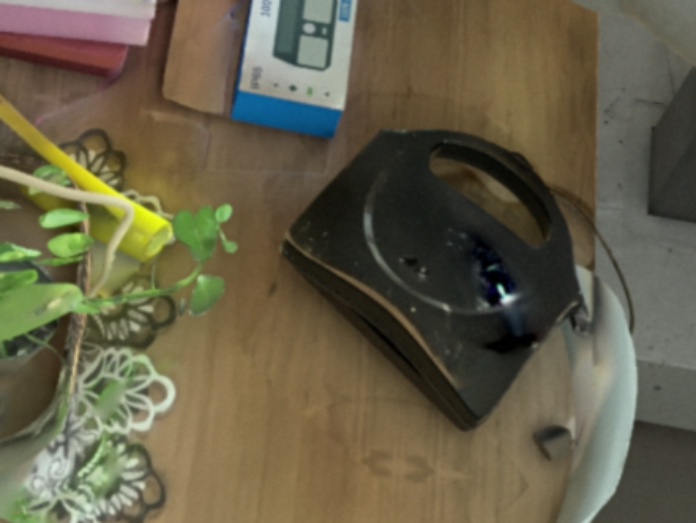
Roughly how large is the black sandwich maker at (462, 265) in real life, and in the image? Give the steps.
Actual size ~ 23.5 cm
Edges: (353, 156), (542, 345)
Size in pixels = sqrt((542 - 353)**2 + (345 - 156)**2) = 267 px
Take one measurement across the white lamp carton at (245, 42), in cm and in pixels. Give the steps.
Actual size ~ 17.6 cm
Edges: (172, 28), (350, 62)
Size in pixels = sqrt((350 - 172)**2 + (62 - 28)**2) = 181 px
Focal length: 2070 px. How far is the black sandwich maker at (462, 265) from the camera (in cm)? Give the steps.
Depth = focal length * actual size / size in pixels = 2070 * 23.5 / 267 = 182.2 cm
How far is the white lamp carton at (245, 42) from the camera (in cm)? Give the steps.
Depth = focal length * actual size / size in pixels = 2070 * 17.6 / 181 = 201.3 cm
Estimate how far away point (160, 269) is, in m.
1.890
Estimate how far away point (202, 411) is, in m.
1.824
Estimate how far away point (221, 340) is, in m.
1.858
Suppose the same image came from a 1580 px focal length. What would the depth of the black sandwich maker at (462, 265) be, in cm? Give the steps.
Depth = focal length * actual size / size in pixels = 1580 * 23.5 / 267 = 139.1 cm
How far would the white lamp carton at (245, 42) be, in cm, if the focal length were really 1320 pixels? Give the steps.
Depth = focal length * actual size / size in pixels = 1320 * 17.6 / 181 = 128.4 cm
